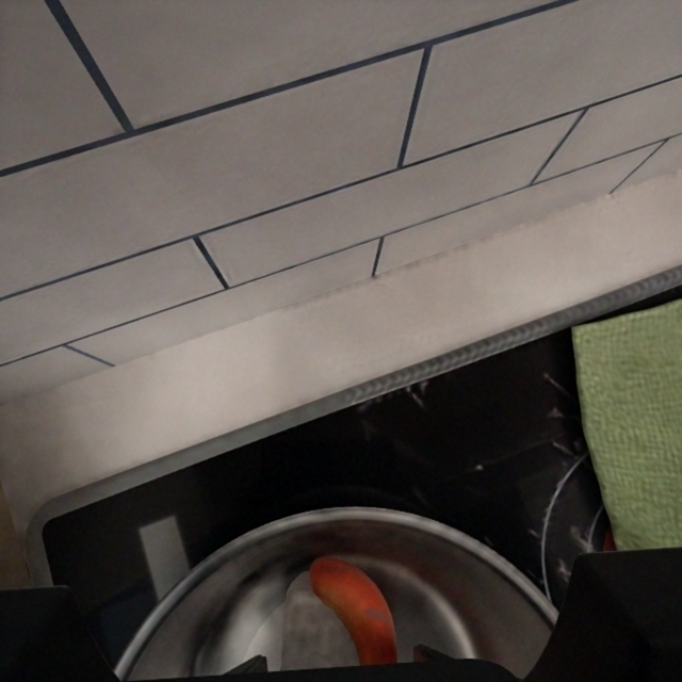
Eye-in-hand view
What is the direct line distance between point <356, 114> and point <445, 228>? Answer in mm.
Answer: Looks like 83 mm.
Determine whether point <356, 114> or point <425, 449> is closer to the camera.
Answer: That would be point <356, 114>.
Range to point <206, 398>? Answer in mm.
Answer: About 180 mm.
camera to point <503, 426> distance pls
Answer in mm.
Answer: I'd say 176 mm.
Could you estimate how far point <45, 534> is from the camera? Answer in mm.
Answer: About 166 mm from the camera.
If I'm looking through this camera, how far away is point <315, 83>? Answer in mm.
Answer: It's roughly 83 mm from the lens.
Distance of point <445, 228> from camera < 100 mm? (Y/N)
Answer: N
